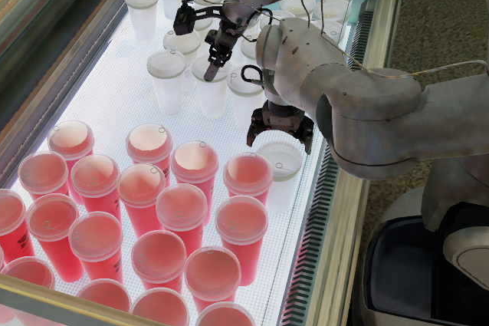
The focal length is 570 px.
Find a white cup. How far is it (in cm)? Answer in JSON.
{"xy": [164, 62], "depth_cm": 131.6}
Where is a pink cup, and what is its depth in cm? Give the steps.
Location: (93, 228)
Edges: (70, 249), (121, 248)
Span in pixels = sqrt((121 - 70)^2 + (249 - 248)^2) = 51 px
Actual span: about 8.3 cm
Depth = focal length * actual span / span in pixels = 570 * 8.3 / 51 = 92.8 cm
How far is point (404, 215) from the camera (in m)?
1.459
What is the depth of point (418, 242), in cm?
149.0
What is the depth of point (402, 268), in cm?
147.6
